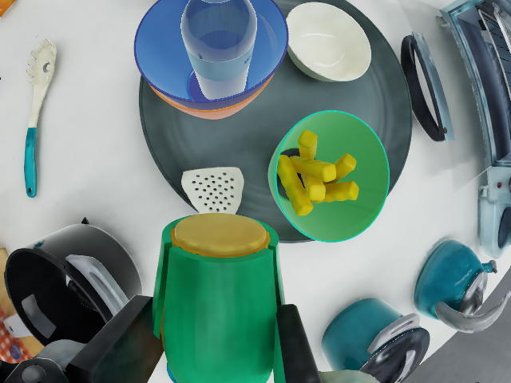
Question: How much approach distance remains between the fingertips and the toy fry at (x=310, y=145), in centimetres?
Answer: Along the gripper's pointing direction, the toy fry at (x=310, y=145) lies ahead of the fingertips by 8.8 cm.

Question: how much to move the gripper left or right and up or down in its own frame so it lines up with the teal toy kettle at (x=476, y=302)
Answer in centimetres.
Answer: The in-plane displacement from the gripper axis to the teal toy kettle at (x=476, y=302) amounts to 30.2 cm to the right and 11.1 cm down.

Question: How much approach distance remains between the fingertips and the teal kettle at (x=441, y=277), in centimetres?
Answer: Along the gripper's pointing direction, the teal kettle at (x=441, y=277) lies ahead of the fingertips by 14.8 cm.

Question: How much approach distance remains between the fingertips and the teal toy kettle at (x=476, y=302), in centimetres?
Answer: Along the gripper's pointing direction, the teal toy kettle at (x=476, y=302) lies ahead of the fingertips by 11.0 cm.

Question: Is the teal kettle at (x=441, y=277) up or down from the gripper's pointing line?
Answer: To aim directly at the teal kettle at (x=441, y=277), the end effector must shift, in its own frame, down.

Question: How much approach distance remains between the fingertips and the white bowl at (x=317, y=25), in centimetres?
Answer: Along the gripper's pointing direction, the white bowl at (x=317, y=25) lies ahead of the fingertips by 12.8 cm.

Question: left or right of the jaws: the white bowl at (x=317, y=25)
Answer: The white bowl at (x=317, y=25) is positioned to the gripper's right.

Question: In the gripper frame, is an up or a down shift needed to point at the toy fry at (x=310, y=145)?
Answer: In gripper coordinates, pointing straight at the toy fry at (x=310, y=145) requires the gripper to move up.

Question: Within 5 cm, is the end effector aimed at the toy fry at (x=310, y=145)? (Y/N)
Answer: N

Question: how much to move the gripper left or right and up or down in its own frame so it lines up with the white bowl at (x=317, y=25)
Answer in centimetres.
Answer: In the end effector's frame, pointing the fingers straight at the white bowl at (x=317, y=25) calls for a shift of 7.3 cm to the right and 19.6 cm up.

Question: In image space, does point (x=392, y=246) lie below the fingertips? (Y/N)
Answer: N.

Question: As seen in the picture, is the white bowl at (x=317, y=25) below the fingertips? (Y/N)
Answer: N.

